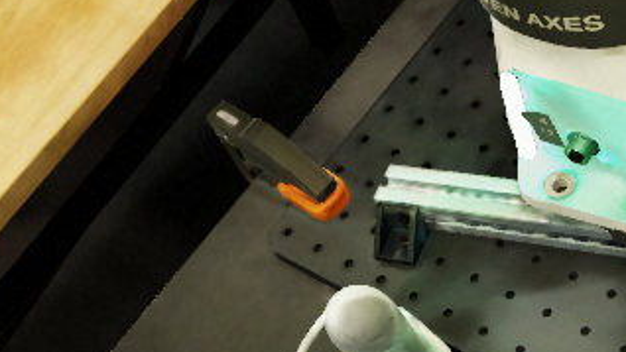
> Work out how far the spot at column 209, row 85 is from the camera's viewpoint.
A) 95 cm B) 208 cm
B)
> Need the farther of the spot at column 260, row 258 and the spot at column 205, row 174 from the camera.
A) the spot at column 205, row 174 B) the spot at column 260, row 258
A)
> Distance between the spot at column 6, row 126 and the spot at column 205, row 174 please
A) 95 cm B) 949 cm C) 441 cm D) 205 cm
A)
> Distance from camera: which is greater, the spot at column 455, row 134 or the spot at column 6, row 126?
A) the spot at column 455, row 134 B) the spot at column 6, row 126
B)
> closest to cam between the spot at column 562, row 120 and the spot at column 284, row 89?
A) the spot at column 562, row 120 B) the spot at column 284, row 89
A)
